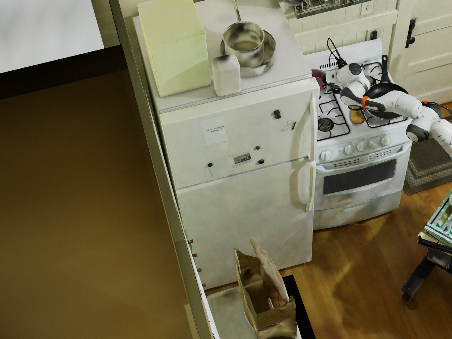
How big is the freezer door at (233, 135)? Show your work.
Real size ≈ 71.7 cm
Edges: (167, 150), (318, 118)
Apparent size = √((318 - 167)² + (150 - 118)²) = 154 px
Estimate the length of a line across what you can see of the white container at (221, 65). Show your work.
Real size ≈ 12.3 cm
Edges: (212, 76), (240, 73)
Apparent size = √((240 - 212)² + (76 - 73)²) = 28 px
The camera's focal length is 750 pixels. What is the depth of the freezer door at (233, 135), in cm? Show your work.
Distance = focal length · real size / apparent size = 750 · 71.7 / 154 = 349.2 cm
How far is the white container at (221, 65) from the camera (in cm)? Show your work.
Distance = focal length · real size / apparent size = 750 · 12.3 / 28 = 329.5 cm
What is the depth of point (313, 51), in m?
4.400
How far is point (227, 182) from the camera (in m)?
3.780
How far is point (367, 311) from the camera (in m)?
4.538
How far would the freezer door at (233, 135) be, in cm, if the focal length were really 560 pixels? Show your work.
Distance = focal length · real size / apparent size = 560 · 71.7 / 154 = 260.7 cm
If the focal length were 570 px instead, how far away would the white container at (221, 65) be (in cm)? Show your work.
Distance = focal length · real size / apparent size = 570 · 12.3 / 28 = 250.4 cm
